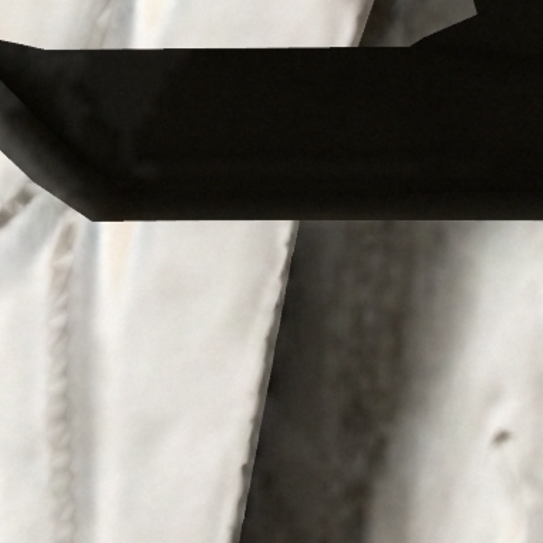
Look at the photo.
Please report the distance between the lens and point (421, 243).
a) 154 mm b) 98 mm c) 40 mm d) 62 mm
b)

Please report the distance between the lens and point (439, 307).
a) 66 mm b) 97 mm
b)

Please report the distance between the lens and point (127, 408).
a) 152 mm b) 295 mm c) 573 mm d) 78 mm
d)

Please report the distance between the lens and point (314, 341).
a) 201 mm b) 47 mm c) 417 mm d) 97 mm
d)

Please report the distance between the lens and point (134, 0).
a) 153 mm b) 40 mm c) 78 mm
c)

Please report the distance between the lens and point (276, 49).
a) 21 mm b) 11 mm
a)

